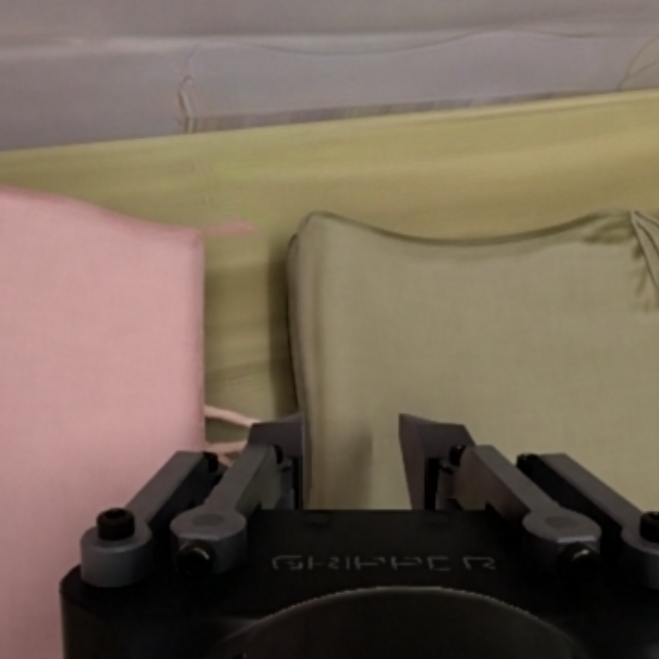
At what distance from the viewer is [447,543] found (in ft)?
0.43

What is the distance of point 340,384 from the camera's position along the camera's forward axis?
0.26 meters

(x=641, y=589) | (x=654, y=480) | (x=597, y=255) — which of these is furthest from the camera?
(x=597, y=255)

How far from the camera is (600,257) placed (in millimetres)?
298

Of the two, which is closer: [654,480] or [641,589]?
[641,589]

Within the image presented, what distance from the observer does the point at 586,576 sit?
0.382 ft

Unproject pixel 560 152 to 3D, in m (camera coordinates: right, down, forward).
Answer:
(0.098, -0.075, 0.352)

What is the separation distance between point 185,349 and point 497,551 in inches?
5.48

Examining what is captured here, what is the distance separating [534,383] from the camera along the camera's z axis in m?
0.28

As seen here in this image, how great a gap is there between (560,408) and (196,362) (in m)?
0.12

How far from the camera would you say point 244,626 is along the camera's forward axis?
0.335 feet

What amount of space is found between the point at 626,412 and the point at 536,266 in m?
0.06

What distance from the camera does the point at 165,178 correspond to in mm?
305

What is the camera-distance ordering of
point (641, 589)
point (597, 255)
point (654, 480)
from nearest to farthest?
1. point (641, 589)
2. point (654, 480)
3. point (597, 255)

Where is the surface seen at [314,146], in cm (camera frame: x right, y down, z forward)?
(-0.6, -7.2, 32.4)

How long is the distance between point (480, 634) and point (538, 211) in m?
0.28

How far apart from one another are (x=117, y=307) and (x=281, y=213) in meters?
0.09

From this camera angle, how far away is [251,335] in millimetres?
293

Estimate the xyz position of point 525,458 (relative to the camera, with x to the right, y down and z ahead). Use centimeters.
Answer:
(3.8, 2.5, 16.2)

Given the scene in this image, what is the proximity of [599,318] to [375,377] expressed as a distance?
0.09m

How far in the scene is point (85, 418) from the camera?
233 millimetres

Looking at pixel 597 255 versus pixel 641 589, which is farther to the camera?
pixel 597 255
